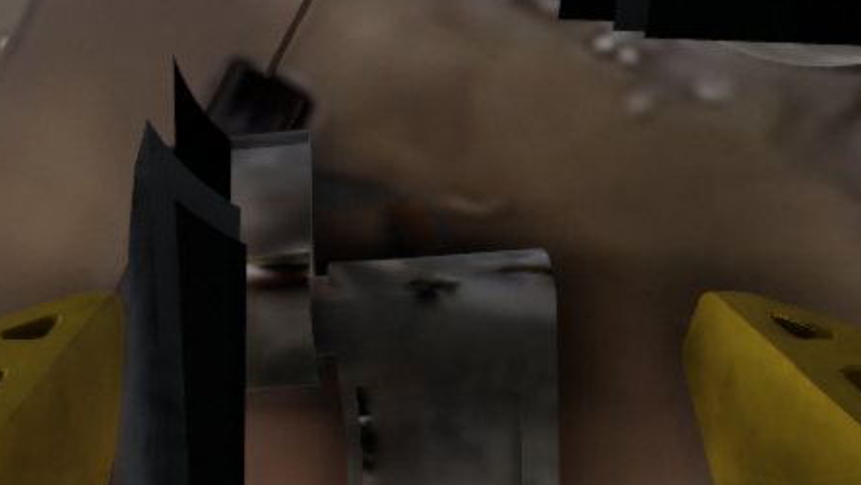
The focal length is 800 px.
Measure the gap from the fingertips to point (x=460, y=24).

Approximately 43 millimeters

How far forward along the gripper's axis does point (x=846, y=142) sit relative to the gripper's fingertips?

Approximately 20 millimeters

Point (x=846, y=142), left or right of the fingertips, and how much?

Right: 64 millimeters

